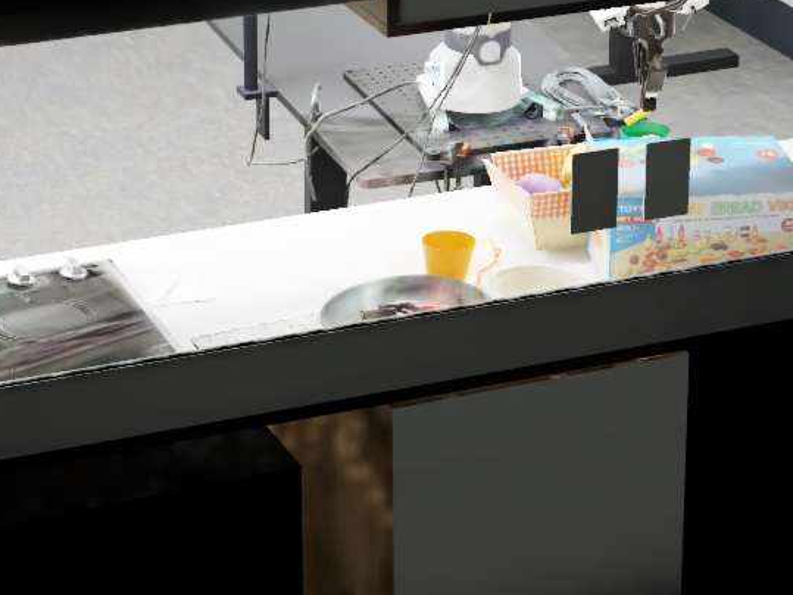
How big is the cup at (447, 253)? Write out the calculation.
Actual size ≈ 7.3 cm
Opposite edges: (422, 248), (471, 258)
Apparent size = √((471 - 422)² + (258 - 248)²) = 50 px
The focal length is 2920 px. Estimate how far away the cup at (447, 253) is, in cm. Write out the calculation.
Depth = focal length · actual size / apparent size = 2920 · 7.3 / 50 = 426.3 cm
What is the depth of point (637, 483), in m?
4.171
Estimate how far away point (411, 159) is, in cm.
498.7
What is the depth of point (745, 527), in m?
4.307
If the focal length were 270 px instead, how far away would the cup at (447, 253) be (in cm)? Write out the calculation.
Depth = focal length · actual size / apparent size = 270 · 7.3 / 50 = 39.4 cm
